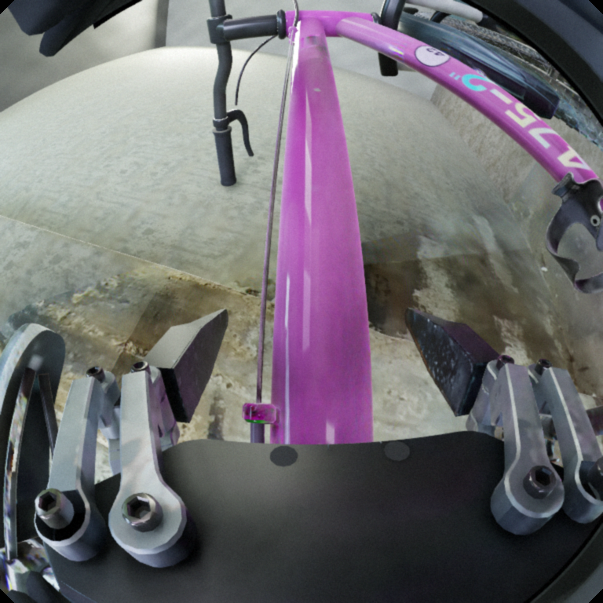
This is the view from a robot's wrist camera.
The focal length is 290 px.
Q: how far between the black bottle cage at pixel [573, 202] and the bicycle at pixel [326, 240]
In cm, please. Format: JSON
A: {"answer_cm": 22.8}
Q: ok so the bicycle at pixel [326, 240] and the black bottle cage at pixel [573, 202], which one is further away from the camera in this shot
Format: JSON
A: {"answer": "black bottle cage"}
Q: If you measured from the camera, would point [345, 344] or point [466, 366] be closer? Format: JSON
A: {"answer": "point [466, 366]"}
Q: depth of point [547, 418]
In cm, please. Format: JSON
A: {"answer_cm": 18.5}
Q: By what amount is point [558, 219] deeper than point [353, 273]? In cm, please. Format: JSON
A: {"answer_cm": 5.7}
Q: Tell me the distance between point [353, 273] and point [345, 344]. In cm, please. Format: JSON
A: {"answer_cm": 2.8}
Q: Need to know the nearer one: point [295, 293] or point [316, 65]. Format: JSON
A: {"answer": "point [295, 293]"}
